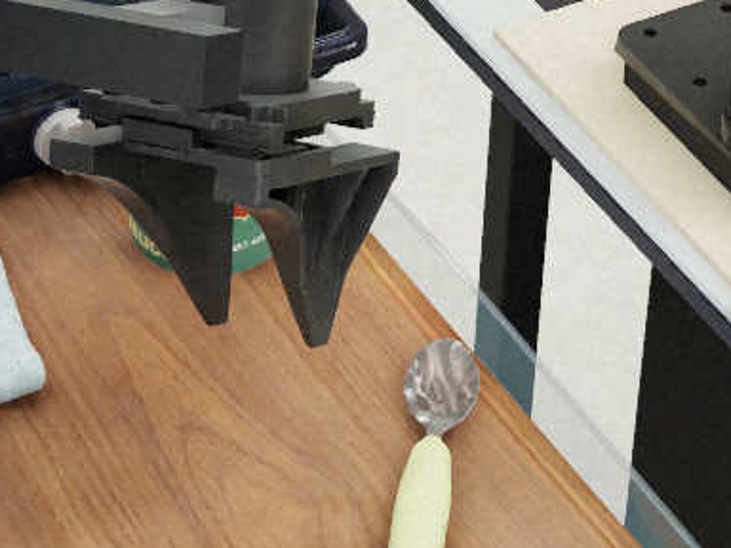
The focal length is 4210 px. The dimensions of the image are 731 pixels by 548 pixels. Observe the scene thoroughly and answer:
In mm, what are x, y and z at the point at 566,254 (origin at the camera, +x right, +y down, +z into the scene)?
(135, -13, 2839)

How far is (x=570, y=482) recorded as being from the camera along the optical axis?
1659 mm

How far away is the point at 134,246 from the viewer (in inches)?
69.35

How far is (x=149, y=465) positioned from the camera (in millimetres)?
1658

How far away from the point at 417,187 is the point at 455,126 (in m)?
0.074

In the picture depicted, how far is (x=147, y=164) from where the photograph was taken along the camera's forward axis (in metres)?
1.538

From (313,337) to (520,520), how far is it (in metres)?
0.128

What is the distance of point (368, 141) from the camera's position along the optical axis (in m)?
2.925

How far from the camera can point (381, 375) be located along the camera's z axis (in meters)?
1.704

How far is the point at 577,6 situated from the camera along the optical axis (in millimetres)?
1896

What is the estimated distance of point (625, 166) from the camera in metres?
1.808

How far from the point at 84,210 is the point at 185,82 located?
35.8 centimetres

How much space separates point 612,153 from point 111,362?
25.2cm

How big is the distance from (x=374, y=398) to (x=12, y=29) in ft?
0.979

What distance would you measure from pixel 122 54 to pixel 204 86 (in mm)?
33

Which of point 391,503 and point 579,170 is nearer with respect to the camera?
point 391,503

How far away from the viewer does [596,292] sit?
2809 millimetres

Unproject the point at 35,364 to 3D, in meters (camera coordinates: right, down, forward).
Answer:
(-0.131, 0.036, 1.676)

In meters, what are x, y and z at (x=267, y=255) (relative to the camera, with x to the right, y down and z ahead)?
(-0.041, -0.008, 1.756)
